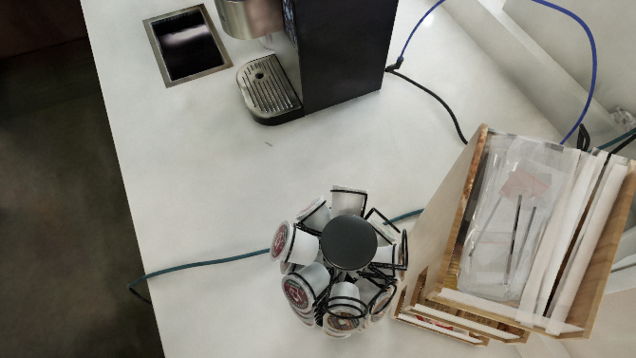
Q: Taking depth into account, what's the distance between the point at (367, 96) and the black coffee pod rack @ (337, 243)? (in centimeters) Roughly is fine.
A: 61
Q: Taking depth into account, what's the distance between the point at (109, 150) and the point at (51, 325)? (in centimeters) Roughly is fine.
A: 84
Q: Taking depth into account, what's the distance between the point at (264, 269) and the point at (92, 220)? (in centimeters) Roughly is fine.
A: 136
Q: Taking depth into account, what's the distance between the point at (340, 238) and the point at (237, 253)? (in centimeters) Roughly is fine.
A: 40
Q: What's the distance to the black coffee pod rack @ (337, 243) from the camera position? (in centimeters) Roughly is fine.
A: 40
